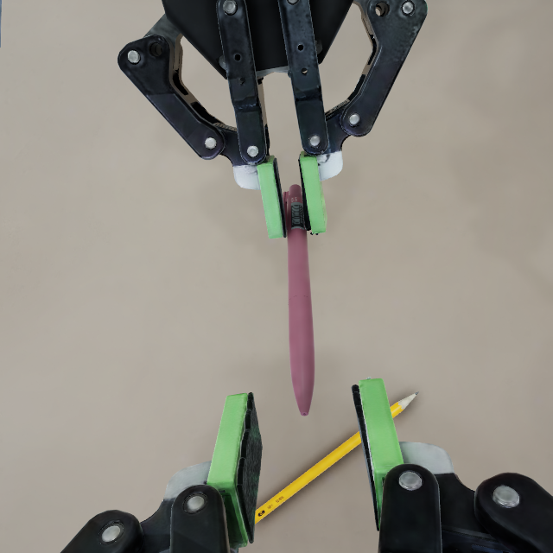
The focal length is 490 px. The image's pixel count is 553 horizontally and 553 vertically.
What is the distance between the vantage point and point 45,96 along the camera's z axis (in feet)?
1.578

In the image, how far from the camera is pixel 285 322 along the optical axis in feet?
1.326

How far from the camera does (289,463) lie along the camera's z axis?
0.381m

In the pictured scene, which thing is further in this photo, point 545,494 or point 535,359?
point 535,359

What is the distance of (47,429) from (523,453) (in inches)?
14.82

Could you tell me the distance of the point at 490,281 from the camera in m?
0.389

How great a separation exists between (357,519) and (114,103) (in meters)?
0.419

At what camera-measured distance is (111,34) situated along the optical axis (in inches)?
19.12

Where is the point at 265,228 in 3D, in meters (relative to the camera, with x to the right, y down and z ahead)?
(-0.009, -0.041, 0.423)

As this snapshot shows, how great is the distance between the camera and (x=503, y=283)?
387mm

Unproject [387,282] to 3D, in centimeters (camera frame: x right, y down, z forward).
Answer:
(9.0, 0.5, 40.0)

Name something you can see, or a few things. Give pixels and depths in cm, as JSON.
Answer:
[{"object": "dusky pink pen", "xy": [304, 329], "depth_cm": 19.3}, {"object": "yellow pencil", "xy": [309, 473], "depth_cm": 37.1}]

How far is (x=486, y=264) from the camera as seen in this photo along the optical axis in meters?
0.392

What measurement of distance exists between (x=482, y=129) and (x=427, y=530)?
15.38 inches

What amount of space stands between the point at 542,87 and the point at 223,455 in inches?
16.77

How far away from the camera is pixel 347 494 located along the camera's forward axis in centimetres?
37.1

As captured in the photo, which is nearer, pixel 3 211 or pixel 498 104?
pixel 498 104

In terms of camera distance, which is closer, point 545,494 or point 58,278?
point 545,494
